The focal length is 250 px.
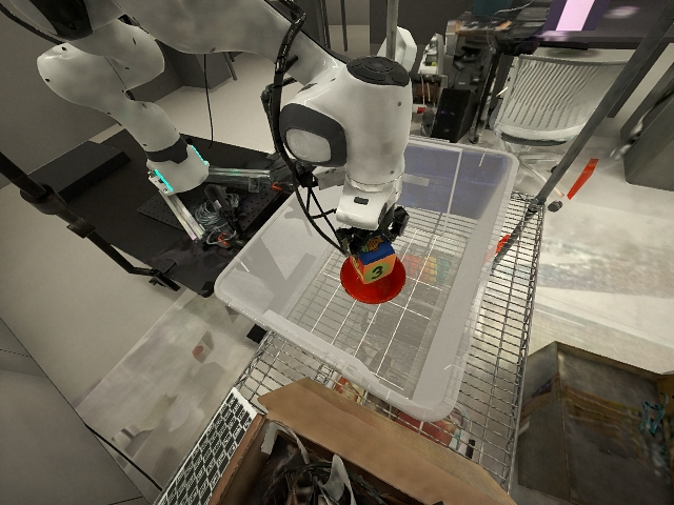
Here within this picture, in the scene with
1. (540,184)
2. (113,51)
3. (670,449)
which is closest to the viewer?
(113,51)

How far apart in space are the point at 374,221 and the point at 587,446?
104.3cm

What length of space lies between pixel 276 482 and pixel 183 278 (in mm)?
582

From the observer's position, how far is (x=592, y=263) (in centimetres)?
139.2

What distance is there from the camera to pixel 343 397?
0.51m

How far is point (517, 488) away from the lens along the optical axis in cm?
91.8

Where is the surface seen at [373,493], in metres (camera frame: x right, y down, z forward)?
(0.042, 0.278, 0.292)

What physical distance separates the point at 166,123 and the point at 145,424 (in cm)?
132.2

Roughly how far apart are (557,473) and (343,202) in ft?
3.39

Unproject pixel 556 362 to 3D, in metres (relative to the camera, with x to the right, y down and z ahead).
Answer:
(0.755, 0.378, 0.873)

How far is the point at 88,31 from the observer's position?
0.37 m

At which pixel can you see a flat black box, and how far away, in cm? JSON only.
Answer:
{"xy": [87, 165], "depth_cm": 106.8}

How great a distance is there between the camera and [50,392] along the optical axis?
126.4 centimetres

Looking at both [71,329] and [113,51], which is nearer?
[113,51]

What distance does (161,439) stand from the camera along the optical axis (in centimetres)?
114.1

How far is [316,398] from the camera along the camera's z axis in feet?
1.47

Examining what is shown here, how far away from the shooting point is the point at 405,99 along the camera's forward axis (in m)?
0.28

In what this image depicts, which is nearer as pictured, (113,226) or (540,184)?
(113,226)
